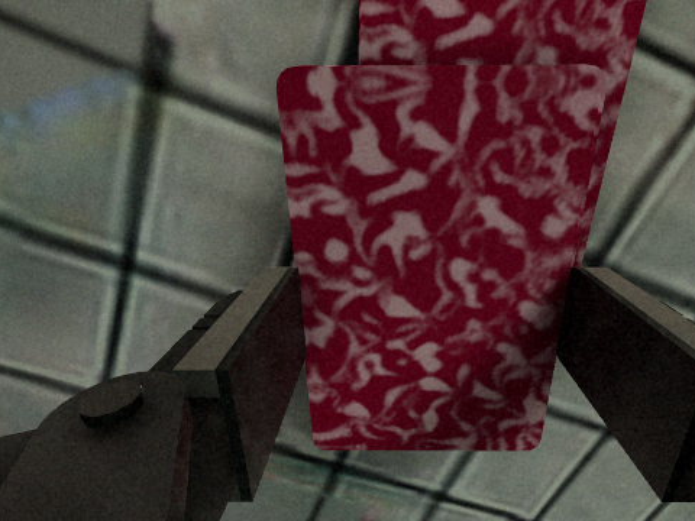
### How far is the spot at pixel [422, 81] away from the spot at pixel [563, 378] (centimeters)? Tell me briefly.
Looks like 9.5 cm.

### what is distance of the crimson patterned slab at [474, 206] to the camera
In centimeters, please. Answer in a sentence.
The depth is 6.8 cm.

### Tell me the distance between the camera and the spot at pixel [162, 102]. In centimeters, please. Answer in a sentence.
It's 8.8 cm away.

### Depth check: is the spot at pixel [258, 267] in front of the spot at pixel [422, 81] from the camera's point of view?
No.

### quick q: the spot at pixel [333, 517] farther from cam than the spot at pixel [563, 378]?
Yes.

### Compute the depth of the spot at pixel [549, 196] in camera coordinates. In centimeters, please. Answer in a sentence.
It's roughly 6.6 cm from the lens.

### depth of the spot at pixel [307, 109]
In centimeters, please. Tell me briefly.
Depth: 6.6 cm.

